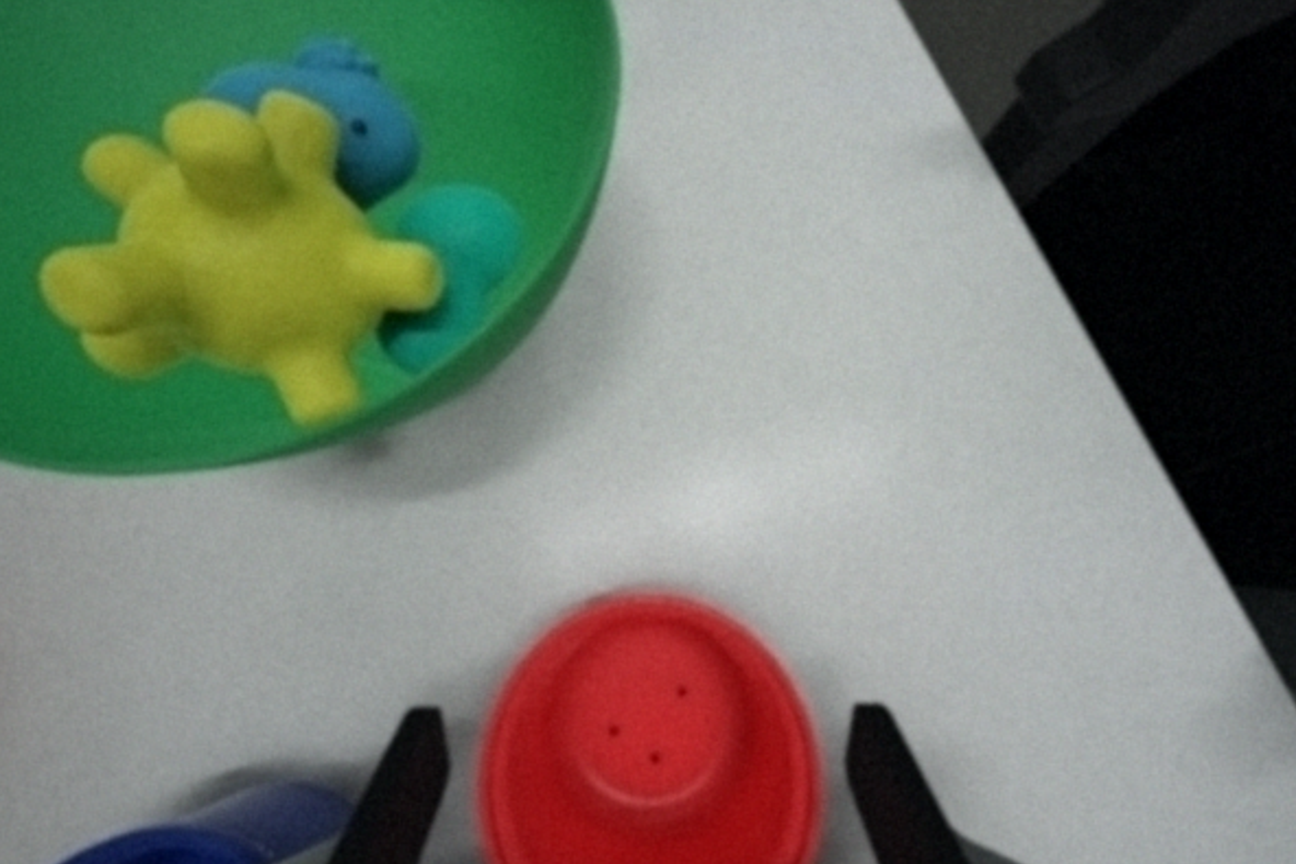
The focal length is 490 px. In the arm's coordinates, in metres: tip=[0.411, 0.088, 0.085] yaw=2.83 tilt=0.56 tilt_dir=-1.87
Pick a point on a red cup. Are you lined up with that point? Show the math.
Red cup: at (603, 738)
Spot straight below the gripper: (648, 658)
Error right in the picture ~ -0.013 m
Error up in the picture ~ -0.020 m
Picture right, in the arm's axes = (cos(yaw), sin(yaw)) = (cos(2.83), sin(2.83)) = (-0.952, 0.307)
Picture up, in the arm's axes = (-sin(yaw), cos(yaw)) = (-0.307, -0.952)
Move = error right * picture right + error up * picture up = -0.013 * (-0.952, 0.307) + (-0.020) * (-0.307, -0.952) = (0.019, 0.015) m
New position = tip + move = (0.411, 0.088) + (0.019, 0.015) = (0.430, 0.103) m
Distance to move = sqrt(0.019**2 + 0.015**2) = 0.024 m
Lined up (within 0.02 m)? 0.024 >= 0.02, so no
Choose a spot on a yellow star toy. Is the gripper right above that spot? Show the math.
Yellow star toy: at (296, 278)
Spot straight below the gripper: (648, 658)
Error right in the picture ~ -0.073 m
Error up in the picture ~ 0.086 m
Picture right, in the arm's axes = (cos(yaw), sin(yaw)) = (cos(2.83), sin(2.83)) = (-0.952, 0.307)
Picture up, in the arm's axes = (-sin(yaw), cos(yaw)) = (-0.307, -0.952)
Move = error right * picture right + error up * picture up = -0.073 * (-0.952, 0.307) + 0.086 * (-0.307, -0.952) = (0.043, -0.104) m
New position = tip + move = (0.411, 0.088) + (0.043, -0.104) = (0.454, -0.016) m
Distance to move = sqrt(0.043**2 + (-0.104)**2) = 0.113 m
Lined up (within 0.02 m)? 0.113 >= 0.02, so no
